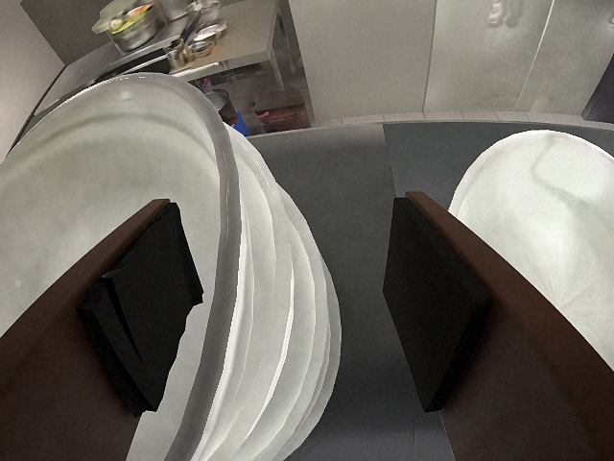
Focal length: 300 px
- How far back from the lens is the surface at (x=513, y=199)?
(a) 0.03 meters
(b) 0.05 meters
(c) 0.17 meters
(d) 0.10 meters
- c
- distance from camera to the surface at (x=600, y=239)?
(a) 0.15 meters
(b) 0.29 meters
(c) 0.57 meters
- a
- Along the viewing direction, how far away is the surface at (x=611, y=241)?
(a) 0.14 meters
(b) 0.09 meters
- a
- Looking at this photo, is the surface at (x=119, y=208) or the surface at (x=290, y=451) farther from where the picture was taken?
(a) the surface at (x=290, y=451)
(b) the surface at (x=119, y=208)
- b
